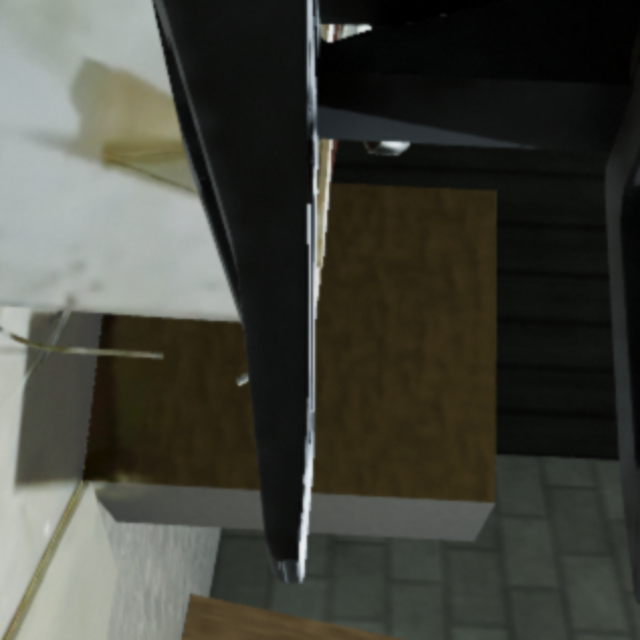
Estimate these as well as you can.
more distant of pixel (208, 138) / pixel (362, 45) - pixel (362, 45)
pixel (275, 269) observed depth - 0.151 m
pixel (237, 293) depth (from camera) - 0.182 m
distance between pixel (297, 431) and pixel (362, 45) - 0.072 m
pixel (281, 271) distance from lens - 0.151 m
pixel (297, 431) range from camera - 0.151 m
